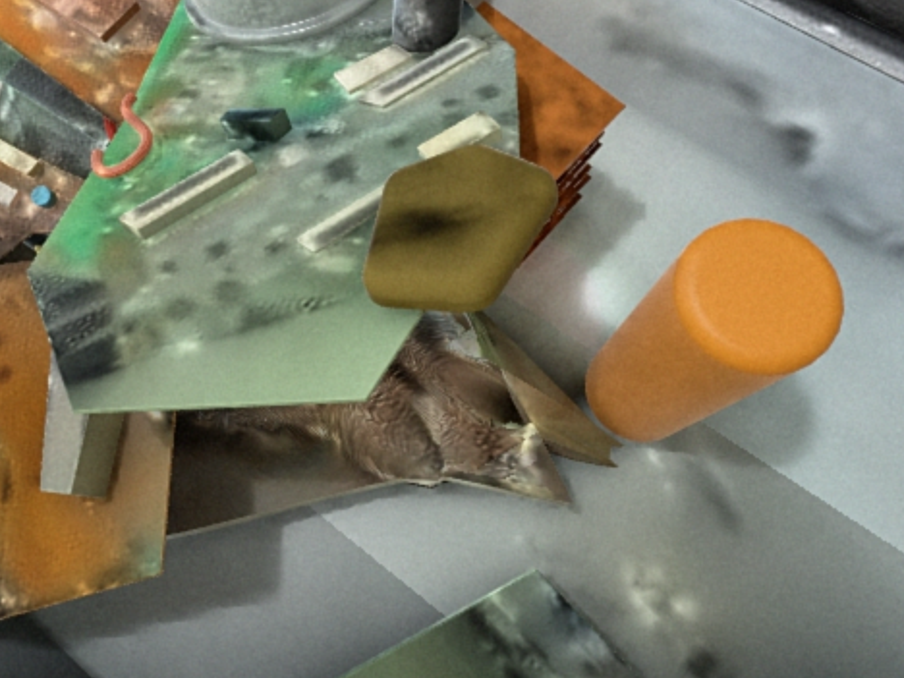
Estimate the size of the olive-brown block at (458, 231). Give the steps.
Physical span ≈ 4.0 cm
Edge pixels: (377, 211), (528, 249)
Span in pixels = √((528 - 377)² + (249 - 211)²) = 156 px
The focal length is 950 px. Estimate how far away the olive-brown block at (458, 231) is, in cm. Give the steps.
Distance = focal length × physical span / span in pixels = 950 × 4.0 / 156 = 24.4 cm
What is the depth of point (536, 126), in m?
0.309
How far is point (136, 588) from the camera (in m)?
0.366
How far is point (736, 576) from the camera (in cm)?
34.4
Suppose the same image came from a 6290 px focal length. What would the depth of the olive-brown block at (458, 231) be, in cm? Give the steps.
Distance = focal length × physical span / span in pixels = 6290 × 4.0 / 156 = 161.3 cm
